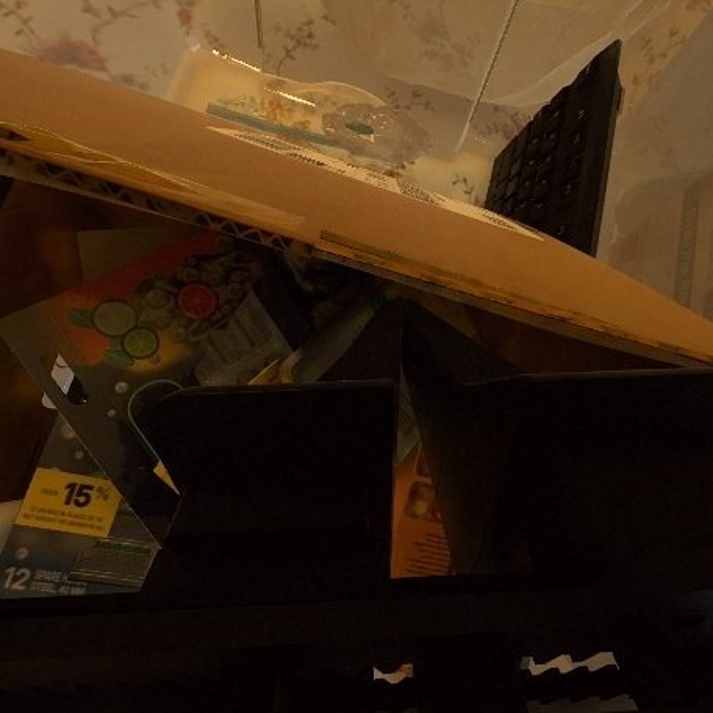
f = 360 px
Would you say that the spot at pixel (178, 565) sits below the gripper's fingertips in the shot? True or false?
True
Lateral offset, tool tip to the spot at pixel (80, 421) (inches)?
6.0 inches to the left
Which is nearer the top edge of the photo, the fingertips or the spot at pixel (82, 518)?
The fingertips
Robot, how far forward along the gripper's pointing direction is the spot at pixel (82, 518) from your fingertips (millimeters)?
19 millimeters
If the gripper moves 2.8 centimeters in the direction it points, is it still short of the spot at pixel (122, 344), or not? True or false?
True
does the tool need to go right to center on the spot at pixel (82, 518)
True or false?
False
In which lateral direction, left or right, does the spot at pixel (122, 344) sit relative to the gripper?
Left
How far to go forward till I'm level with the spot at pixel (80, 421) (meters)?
0.033 meters
